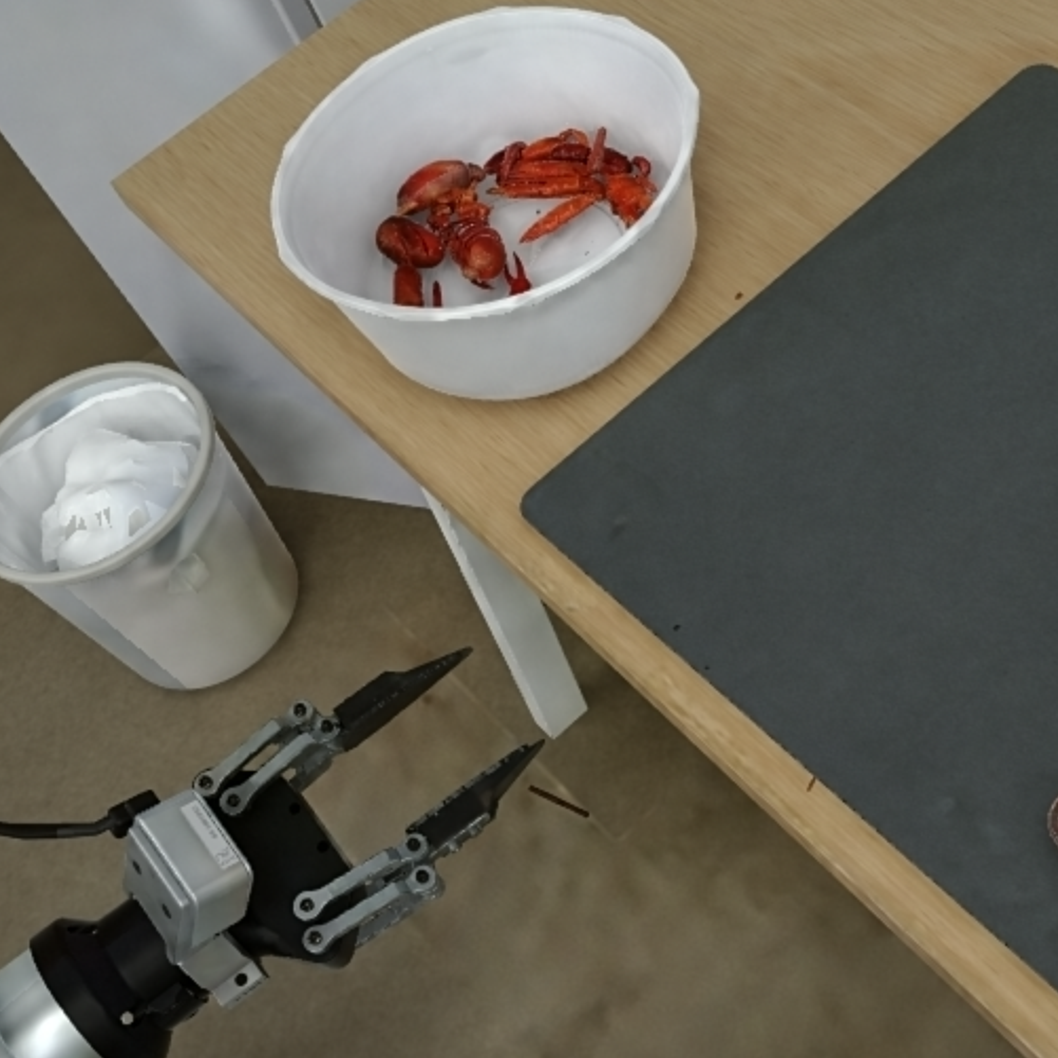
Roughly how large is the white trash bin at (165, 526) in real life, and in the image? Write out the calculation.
Real span ≈ 34.4 cm
Opposite edges: (6, 417), (291, 616)
Span in the image = √((291 - 6)² + (616 - 417)²) = 348 px
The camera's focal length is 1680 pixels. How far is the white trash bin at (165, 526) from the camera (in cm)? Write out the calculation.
Distance from the camera = focal length × real span / span in the image = 1680 × 34.4 / 348 = 166.1 cm
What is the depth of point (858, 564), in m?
0.807
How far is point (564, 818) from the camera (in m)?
1.612
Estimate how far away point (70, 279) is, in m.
2.195
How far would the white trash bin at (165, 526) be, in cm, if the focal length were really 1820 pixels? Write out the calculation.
Distance from the camera = focal length × real span / span in the image = 1820 × 34.4 / 348 = 179.9 cm
